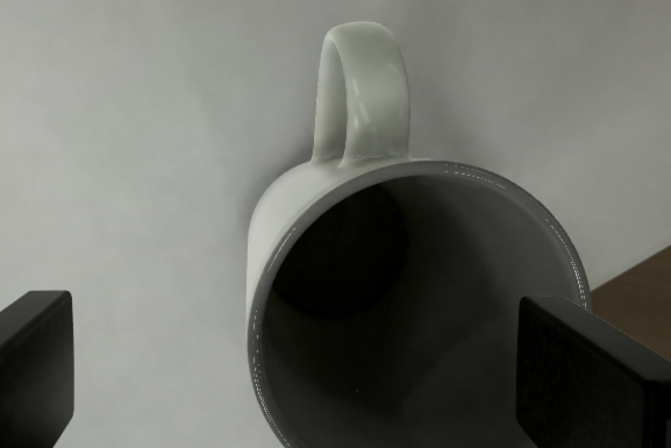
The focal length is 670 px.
### If we only count the gripper's forward direction, how far is the white cup at pixel column 343, row 277 from the fingertips in cm? Tell me briefly.
15.6 centimeters.

### If we only count the gripper's forward direction, how far is the spot at pixel column 311, row 300 from the fingertips in cm? Tell me briefly.
15.5 centimeters.

### Are you pointing at the white cup at pixel column 343, row 277 closely enough that the miss is under 2 centimeters? True or false?
False

### gripper to the spot at pixel column 311, row 300: go left or go right? Tell me briefly.
Right, that's it.

